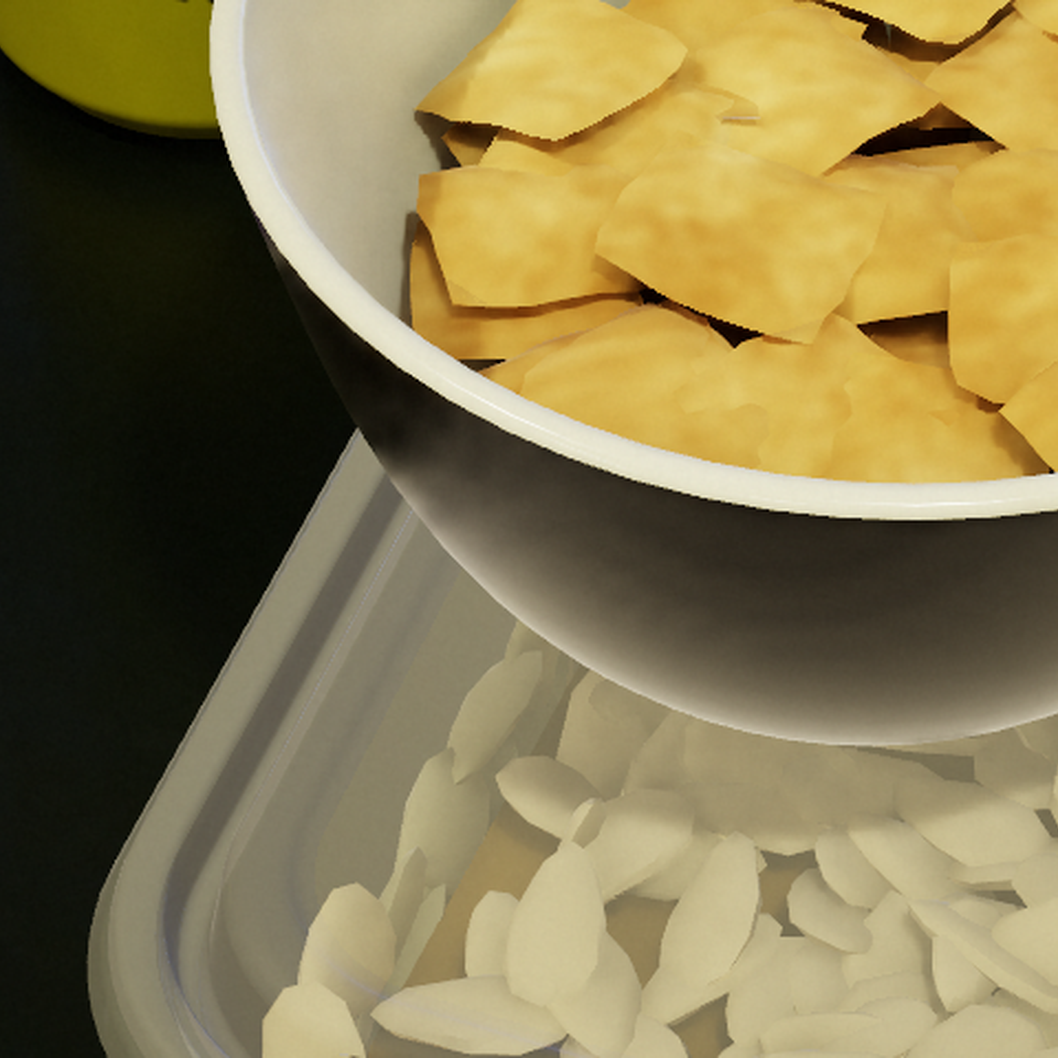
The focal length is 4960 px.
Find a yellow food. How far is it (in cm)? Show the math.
Position in the image: (699, 254)
Edge pixels: (613, 209), (850, 284)
Size in pixels = √((850 − 613)² + (284 − 209)²) = 249 px
Real size ≈ 2.3 cm
Depth = focal length × real size / size in pixels = 4960 × 2.3 / 249 = 45.8 cm
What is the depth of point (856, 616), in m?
0.409
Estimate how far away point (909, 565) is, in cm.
40.1
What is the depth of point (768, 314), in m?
0.440
